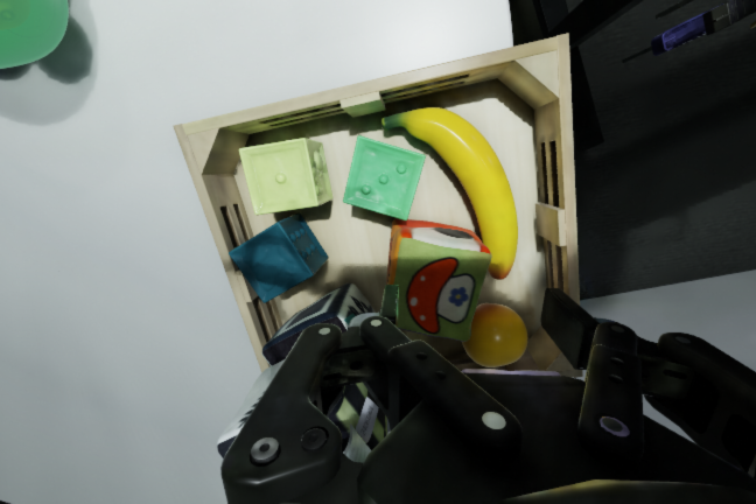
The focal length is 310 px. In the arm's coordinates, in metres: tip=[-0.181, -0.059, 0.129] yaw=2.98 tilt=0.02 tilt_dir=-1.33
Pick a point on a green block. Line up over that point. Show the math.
Green block: at (378, 190)
Going straight down, the gripper lands at: (451, 260)
Error right in the picture ≈ -0.057 m
Error up in the picture ≈ 0.049 m
Picture right, in the arm's axes = (cos(yaw), sin(yaw)) = (cos(2.98), sin(2.98)) = (-0.987, 0.161)
Picture up, in the arm's axes = (-sin(yaw), cos(yaw)) = (-0.161, -0.987)
Move = error right × picture right + error up × picture up = -0.057 × (-0.987, 0.161) + 0.049 × (-0.161, -0.987) = (0.048, -0.058) m
Goal = tip + move = (-0.181, -0.059) + (0.048, -0.058) = (-0.133, -0.117) m
Distance to move = √(0.048² + (-0.058)²) = 0.075 m
Lined up already (within 0.02 m)? 0.075 ≥ 0.02, so no
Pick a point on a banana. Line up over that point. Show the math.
Banana: at (491, 191)
Going straight down, the gripper lands at: (451, 260)
Error right in the picture ≈ 0.037 m
Error up in the picture ≈ 0.048 m
Picture right, in the arm's axes = (cos(yaw), sin(yaw)) = (cos(2.98), sin(2.98)) = (-0.987, 0.161)
Picture up, in the arm's axes = (-sin(yaw), cos(yaw)) = (-0.161, -0.987)
Move = error right × picture right + error up × picture up = 0.037 × (-0.987, 0.161) + 0.048 × (-0.161, -0.987) = (-0.044, -0.041) m
Goal = tip + move = (-0.181, -0.059) + (-0.044, -0.041) = (-0.225, -0.100) m
Distance to move = √((-0.044)² + (-0.041)²) = 0.060 m
Lined up already (within 0.02 m)? 0.060 ≥ 0.02, so no
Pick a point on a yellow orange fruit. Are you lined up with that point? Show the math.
Yellow orange fruit: at (495, 342)
Going straight down, the gripper lands at: (451, 260)
Error right in the picture ≈ 0.047 m
Error up in the picture ≈ -0.084 m
Picture right, in the arm's axes = (cos(yaw), sin(yaw)) = (cos(2.98), sin(2.98)) = (-0.987, 0.161)
Picture up, in the arm's axes = (-sin(yaw), cos(yaw)) = (-0.161, -0.987)
Move = error right × picture right + error up × picture up = 0.047 × (-0.987, 0.161) + (-0.084) × (-0.161, -0.987) = (-0.033, 0.090) m
Goal = tip + move = (-0.181, -0.059) + (-0.033, 0.090) = (-0.214, 0.031) m
Distance to move = √((-0.033)² + 0.090²) = 0.096 m
Lined up (within 0.02 m)? 0.096 ≥ 0.02, so no
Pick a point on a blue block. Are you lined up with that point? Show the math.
Blue block: at (291, 253)
Going straight down, the gripper lands at: (451, 260)
Error right in the picture ≈ -0.132 m
Error up in the picture ≈ -0.005 m (measured in the arm's xy plane; from this camera angle, the point appears above the landing spot)
Picture right, in the arm's axes = (cos(yaw), sin(yaw)) = (cos(2.98), sin(2.98)) = (-0.987, 0.161)
Picture up, in the arm's axes = (-sin(yaw), cos(yaw)) = (-0.161, -0.987)
Move = error right × picture right + error up × picture up = -0.132 × (-0.987, 0.161) + (-0.005) × (-0.161, -0.987) = (0.131, -0.016) m
Goal = tip + move = (-0.181, -0.059) + (0.131, -0.016) = (-0.050, -0.075) m
Distance to move = √(0.131² + (-0.016)²) = 0.132 m
Lined up (within 0.02 m)? 0.132 ≥ 0.02, so no
